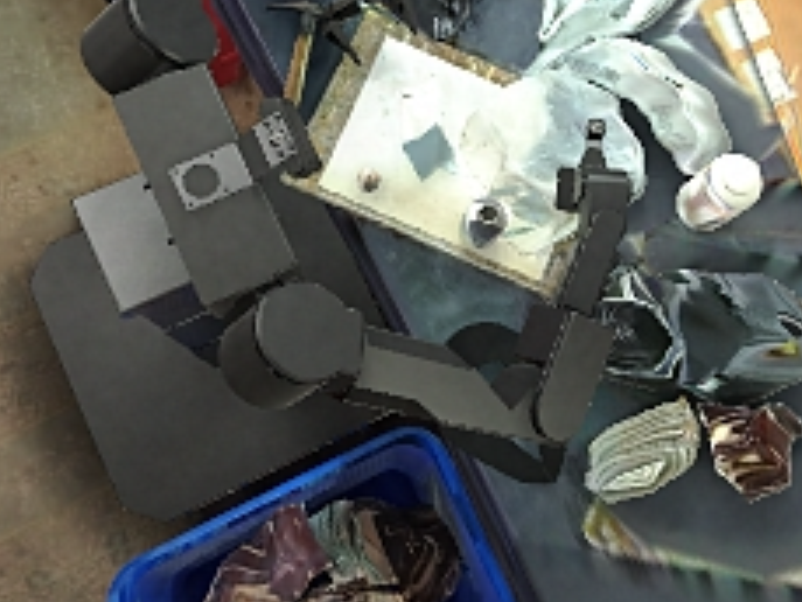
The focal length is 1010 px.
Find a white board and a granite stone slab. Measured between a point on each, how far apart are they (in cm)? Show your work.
White board: pixel (432, 82), depth ~ 169.7 cm
Granite stone slab: pixel (341, 92), depth ~ 167.0 cm
Gap in the image plane ~ 15.0 cm
Depth gap = 169.7 - 167.0 = 2.7 cm
Total distance = sqrt(gap in the image plane**2 + depth gap**2) = sqrt(15.0**2 + 2.7**2) = 15.2 cm
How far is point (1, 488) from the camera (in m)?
2.138
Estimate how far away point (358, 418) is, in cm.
205.5
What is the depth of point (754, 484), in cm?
155.9
